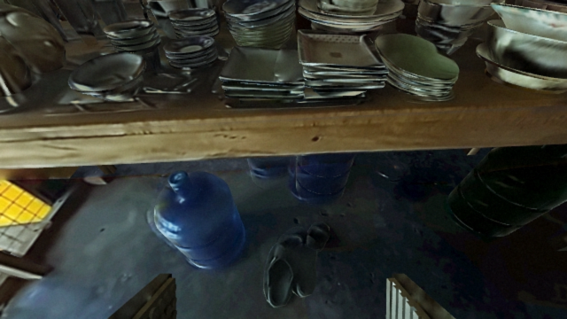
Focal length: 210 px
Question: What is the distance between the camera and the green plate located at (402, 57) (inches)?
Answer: 13.8 in.

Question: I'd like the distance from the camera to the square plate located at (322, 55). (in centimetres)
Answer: 30.7 cm.

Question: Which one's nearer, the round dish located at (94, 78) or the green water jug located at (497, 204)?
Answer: The round dish.

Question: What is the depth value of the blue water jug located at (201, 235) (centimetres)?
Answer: 63.4 cm.

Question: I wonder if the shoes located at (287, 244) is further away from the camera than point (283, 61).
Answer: Yes.

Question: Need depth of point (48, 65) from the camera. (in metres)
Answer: 0.417 m.

